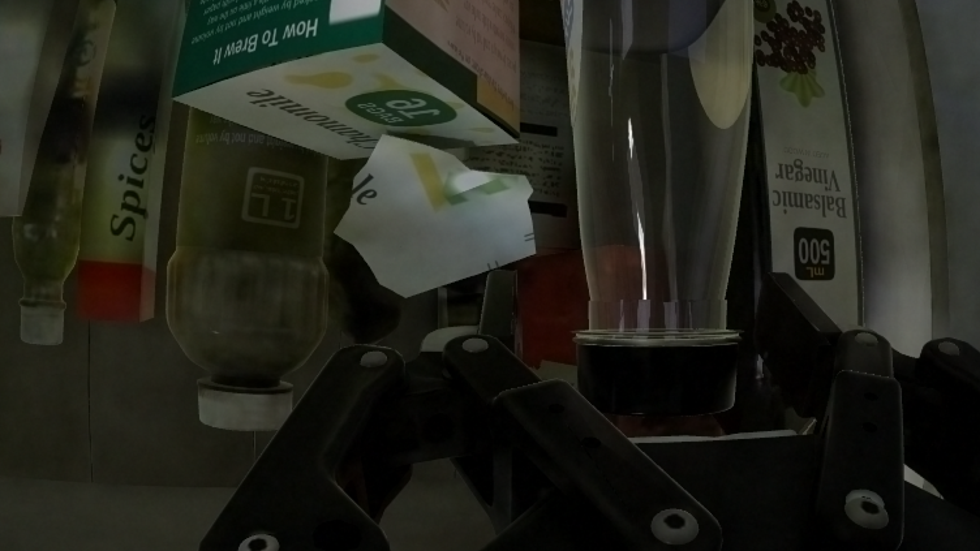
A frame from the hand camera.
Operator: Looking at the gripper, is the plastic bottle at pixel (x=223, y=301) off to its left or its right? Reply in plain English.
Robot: Looks like left.
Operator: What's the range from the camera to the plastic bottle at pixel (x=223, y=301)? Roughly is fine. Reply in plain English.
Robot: 19 centimeters, roughly.
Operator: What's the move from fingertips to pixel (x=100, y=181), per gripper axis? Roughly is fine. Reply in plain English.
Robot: About 22 centimeters to the left, 1 centimeter up and 8 centimeters forward.
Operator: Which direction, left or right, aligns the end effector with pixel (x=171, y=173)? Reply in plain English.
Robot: left
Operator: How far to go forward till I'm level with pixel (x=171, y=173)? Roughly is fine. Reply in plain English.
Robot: About 19 centimeters, forward only.
